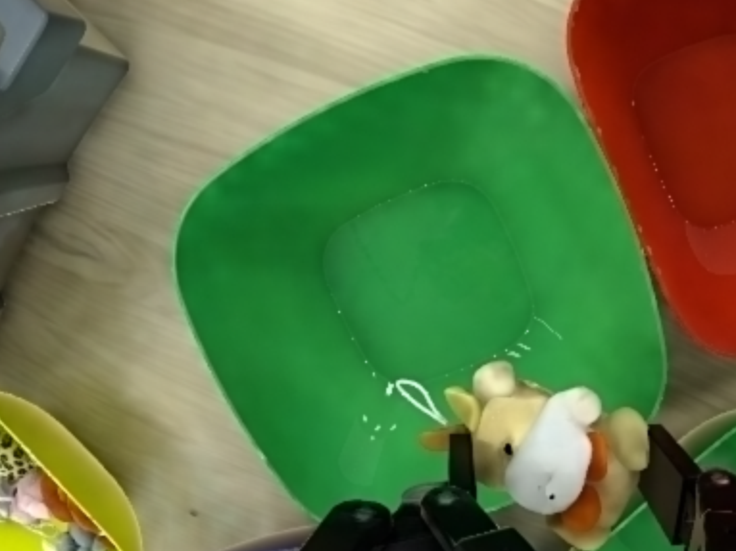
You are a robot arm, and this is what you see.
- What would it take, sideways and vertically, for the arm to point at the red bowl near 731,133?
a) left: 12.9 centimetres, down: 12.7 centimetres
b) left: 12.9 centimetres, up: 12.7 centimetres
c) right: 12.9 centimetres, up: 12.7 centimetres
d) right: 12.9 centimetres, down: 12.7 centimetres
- c
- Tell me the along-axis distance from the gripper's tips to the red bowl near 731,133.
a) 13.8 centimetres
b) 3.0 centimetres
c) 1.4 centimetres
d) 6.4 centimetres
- a
